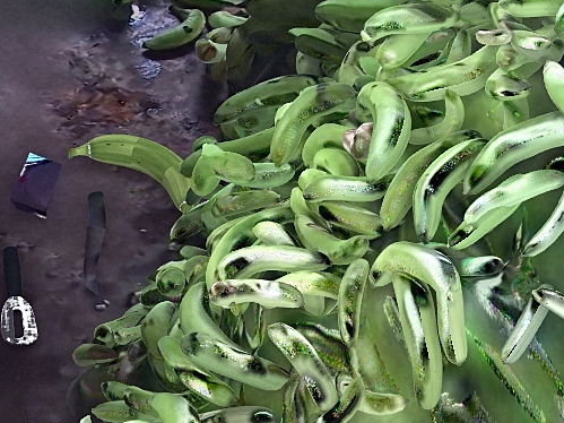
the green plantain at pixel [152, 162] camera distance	3.59 m
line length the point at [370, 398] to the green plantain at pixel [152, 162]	0.73 m
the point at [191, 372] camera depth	3.04 m
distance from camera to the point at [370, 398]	2.96 m
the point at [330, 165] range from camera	3.12 m
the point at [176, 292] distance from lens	3.17 m
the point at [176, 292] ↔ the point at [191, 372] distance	0.16 m
